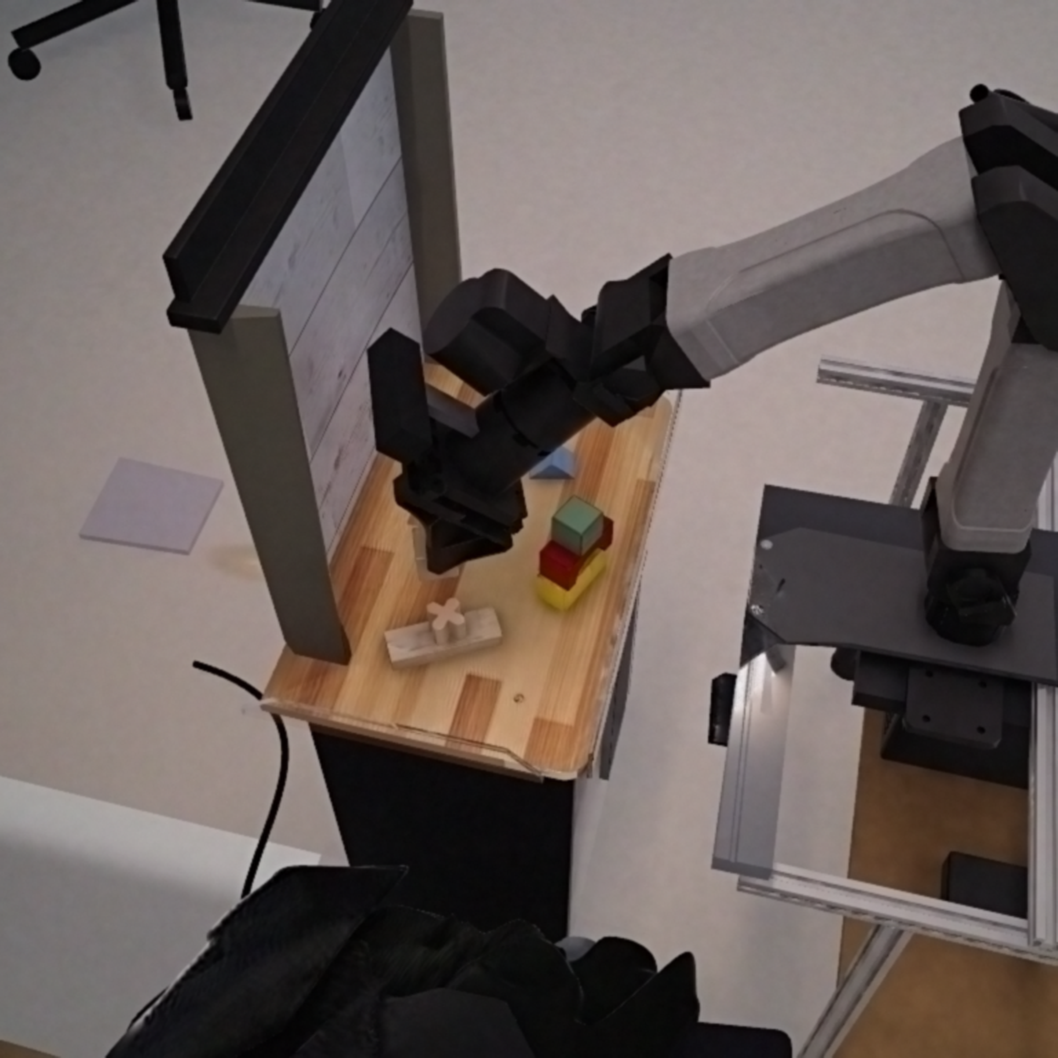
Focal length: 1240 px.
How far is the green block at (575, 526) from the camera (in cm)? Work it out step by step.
True span ≈ 3.9 cm
Opposite edges: (564, 546), (589, 504)
Apparent span = √((589 − 564)² + (546 − 504)²) = 49 px
Depth = focal length × true span ÷ apparent span = 1240 × 3.9 ÷ 49 = 98.7 cm
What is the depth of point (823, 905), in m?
0.869
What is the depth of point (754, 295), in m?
0.700
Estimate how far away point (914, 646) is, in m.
0.942
